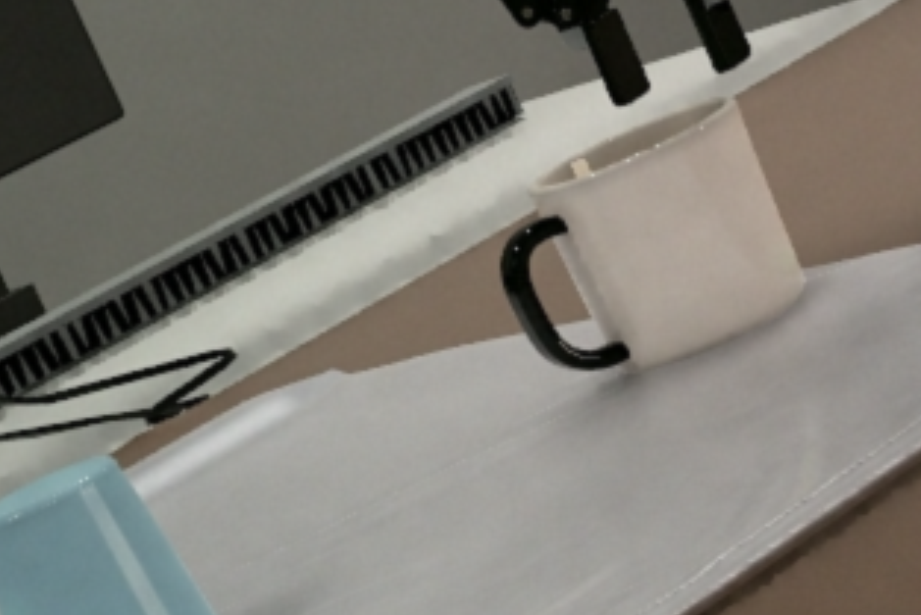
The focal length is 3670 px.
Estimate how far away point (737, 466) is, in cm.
130.0
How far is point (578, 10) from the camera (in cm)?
151.9
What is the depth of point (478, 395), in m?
1.654
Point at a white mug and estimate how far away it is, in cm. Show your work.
Pixel: (663, 233)
Edges: (509, 301), (773, 198)
Span in the image = sqrt((773 - 509)^2 + (301 - 198)^2) = 283 px
Physical span: about 11.9 cm
Distance = focal length * physical span / span in the image = 3670 * 11.9 / 283 = 154.3 cm
